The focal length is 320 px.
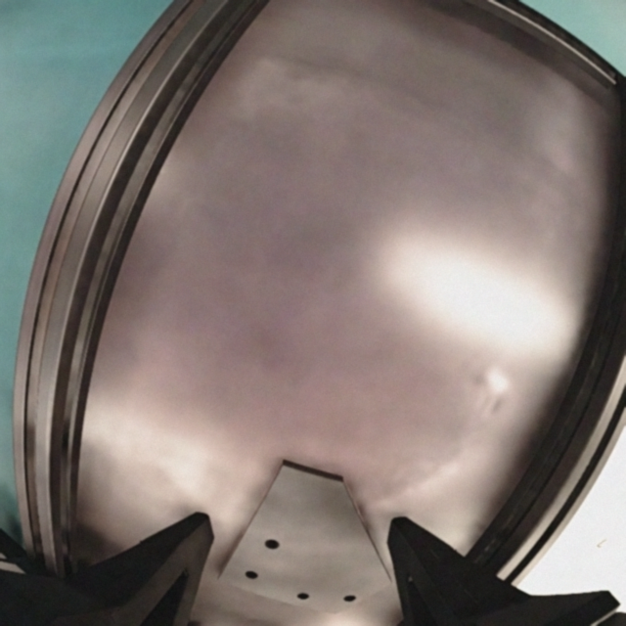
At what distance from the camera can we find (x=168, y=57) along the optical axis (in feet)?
0.198

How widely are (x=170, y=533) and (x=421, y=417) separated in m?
0.084

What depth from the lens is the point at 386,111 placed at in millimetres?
80

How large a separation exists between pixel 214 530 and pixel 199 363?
2.44 inches

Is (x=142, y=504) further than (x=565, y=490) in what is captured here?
Yes

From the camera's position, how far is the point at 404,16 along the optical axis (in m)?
0.076

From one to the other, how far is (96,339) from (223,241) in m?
0.051

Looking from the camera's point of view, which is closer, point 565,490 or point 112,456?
point 565,490

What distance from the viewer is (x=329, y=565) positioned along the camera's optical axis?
0.088 m

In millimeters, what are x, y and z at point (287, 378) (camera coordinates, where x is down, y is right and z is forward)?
(18, -7, 86)

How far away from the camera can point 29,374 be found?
0.069 m

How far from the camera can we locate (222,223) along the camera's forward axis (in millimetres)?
83

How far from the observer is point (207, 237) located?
0.274ft

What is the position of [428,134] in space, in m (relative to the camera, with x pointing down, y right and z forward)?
(-0.052, 0.034, 0.081)

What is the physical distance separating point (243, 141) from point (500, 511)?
150mm

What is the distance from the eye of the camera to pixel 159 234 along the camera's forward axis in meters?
0.083
